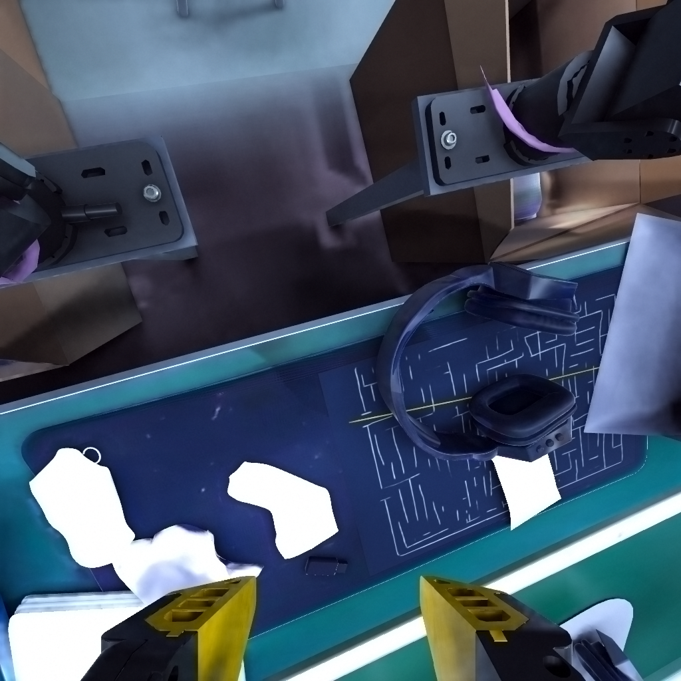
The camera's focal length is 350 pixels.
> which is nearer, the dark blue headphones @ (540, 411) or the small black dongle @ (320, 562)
The dark blue headphones
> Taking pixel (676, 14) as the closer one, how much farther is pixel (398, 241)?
Roughly 82.1 cm
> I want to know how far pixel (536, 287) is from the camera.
Roughly 29.1 cm
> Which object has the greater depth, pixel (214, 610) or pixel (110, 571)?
Pixel (110, 571)
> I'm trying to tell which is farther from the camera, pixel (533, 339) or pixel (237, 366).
Pixel (533, 339)
